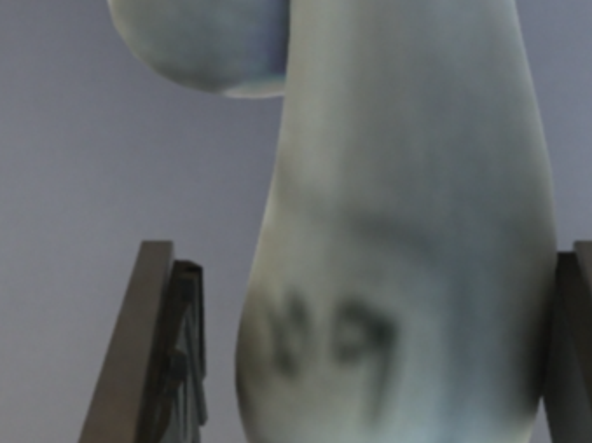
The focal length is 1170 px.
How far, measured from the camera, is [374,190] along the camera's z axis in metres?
0.123

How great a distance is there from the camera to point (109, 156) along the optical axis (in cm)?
19.1

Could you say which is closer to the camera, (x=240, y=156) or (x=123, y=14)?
(x=123, y=14)

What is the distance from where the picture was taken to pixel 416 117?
123 mm

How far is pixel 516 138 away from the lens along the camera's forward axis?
0.418 ft

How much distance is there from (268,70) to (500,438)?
0.051m

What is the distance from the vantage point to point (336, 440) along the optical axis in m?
0.128

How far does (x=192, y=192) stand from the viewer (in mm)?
190

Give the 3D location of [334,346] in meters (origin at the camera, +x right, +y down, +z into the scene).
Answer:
(0.004, 0.013, 0.126)

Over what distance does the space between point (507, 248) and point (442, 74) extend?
2.0cm

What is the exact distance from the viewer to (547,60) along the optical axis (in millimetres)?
188

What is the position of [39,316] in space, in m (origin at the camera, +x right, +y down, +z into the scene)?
(-0.041, 0.015, 0.190)

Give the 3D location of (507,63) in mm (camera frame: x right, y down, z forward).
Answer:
(23, -18, 129)

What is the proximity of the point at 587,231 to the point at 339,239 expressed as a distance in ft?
0.243

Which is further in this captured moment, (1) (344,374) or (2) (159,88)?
(2) (159,88)

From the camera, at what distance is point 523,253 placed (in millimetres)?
129

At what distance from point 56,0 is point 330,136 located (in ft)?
0.280

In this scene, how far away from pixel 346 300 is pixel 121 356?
0.081 feet

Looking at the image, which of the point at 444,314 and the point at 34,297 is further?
the point at 34,297

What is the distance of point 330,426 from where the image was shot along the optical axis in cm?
12.8

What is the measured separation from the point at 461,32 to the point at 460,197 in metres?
0.018
